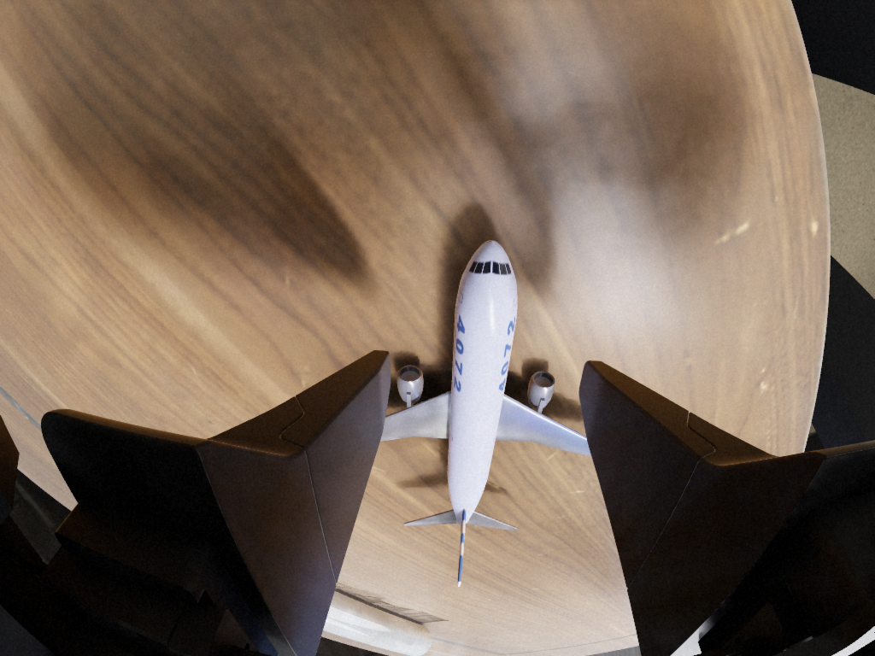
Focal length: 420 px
Which way and how far, horizontally and vertically, to line the fingers up with the long pale grey cylinder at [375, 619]?
(A) left 8.3 centimeters; down 37.2 centimeters
(B) right 8.3 centimeters; up 37.2 centimeters
(C) right 8.3 centimeters; down 37.2 centimeters
(D) left 8.3 centimeters; up 37.2 centimeters
=> (A) left 8.3 centimeters; down 37.2 centimeters
Which way and how far, horizontally and vertically, to line the fingers up with the point at [36, 432]?
(A) right 35.9 centimeters; down 12.4 centimeters
(B) right 35.9 centimeters; up 12.4 centimeters
(C) left 35.9 centimeters; up 12.4 centimeters
(D) left 35.9 centimeters; down 12.4 centimeters
=> (D) left 35.9 centimeters; down 12.4 centimeters
Which way and how far, horizontally and vertically, to line the fingers up with the point at [637, 207]?
(A) left 4.1 centimeters; up 4.3 centimeters
(B) left 4.1 centimeters; down 4.3 centimeters
(C) right 4.1 centimeters; up 4.3 centimeters
(D) right 4.1 centimeters; down 4.3 centimeters
=> (C) right 4.1 centimeters; up 4.3 centimeters
Which way and how far, horizontally and vertically, to line the fingers up with the point at [745, 84]?
(A) right 6.8 centimeters; up 8.2 centimeters
(B) left 6.8 centimeters; down 8.2 centimeters
(C) right 6.8 centimeters; down 8.2 centimeters
(D) left 6.8 centimeters; up 8.2 centimeters
=> (A) right 6.8 centimeters; up 8.2 centimeters
If the gripper moves 2 centimeters in the direction it points, is it still short of the point at [745, 84], or not?
(A) Yes
(B) No
=> (B) No
How far in the gripper's pointing direction does the long pale grey cylinder lie beyond the fingertips?
(A) 19.9 centimeters
(B) 35.7 centimeters
(C) 11.1 centimeters
=> (C) 11.1 centimeters
